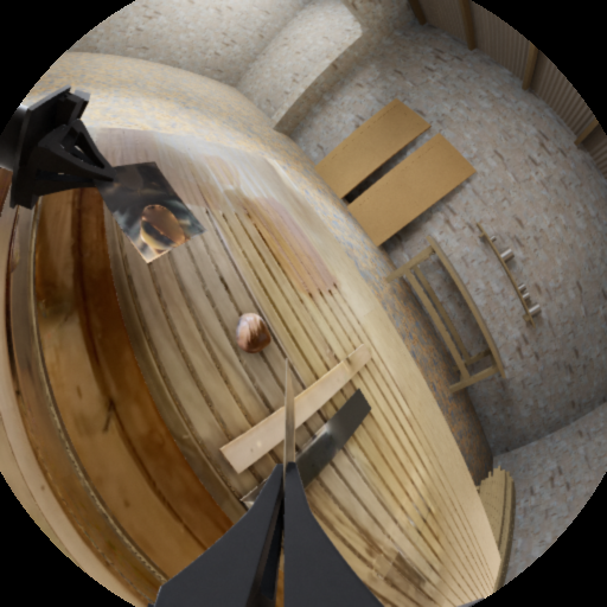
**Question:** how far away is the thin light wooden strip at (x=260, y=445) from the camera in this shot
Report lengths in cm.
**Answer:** 21.1

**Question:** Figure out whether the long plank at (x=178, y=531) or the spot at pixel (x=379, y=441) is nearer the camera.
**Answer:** long plank at (x=178, y=531)

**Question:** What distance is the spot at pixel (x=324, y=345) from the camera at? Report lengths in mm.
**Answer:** 365

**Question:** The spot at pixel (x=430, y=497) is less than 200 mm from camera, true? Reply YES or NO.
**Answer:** NO

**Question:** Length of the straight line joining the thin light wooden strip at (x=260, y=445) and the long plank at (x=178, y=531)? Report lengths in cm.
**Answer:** 12.3

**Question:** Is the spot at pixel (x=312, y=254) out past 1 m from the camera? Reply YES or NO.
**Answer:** NO

